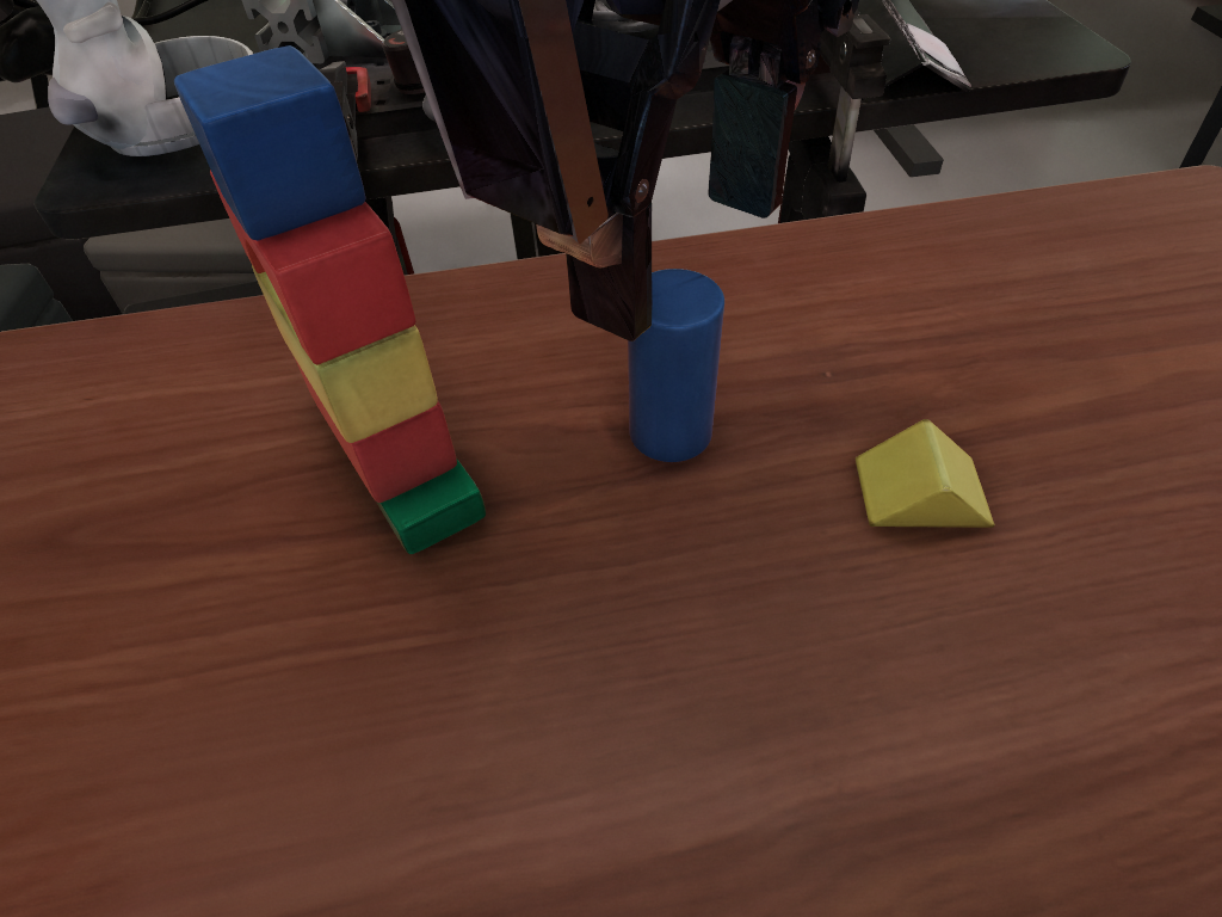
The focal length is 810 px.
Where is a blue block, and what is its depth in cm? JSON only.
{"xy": [283, 125], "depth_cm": 18.0}
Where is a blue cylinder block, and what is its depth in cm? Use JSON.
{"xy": [655, 423], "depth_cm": 26.7}
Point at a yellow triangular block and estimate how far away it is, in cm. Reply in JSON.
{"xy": [917, 481], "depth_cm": 25.3}
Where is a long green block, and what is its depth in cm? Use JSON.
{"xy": [415, 522], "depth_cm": 25.0}
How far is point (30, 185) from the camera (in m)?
1.416
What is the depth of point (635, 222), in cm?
17.8
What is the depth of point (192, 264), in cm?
141.9
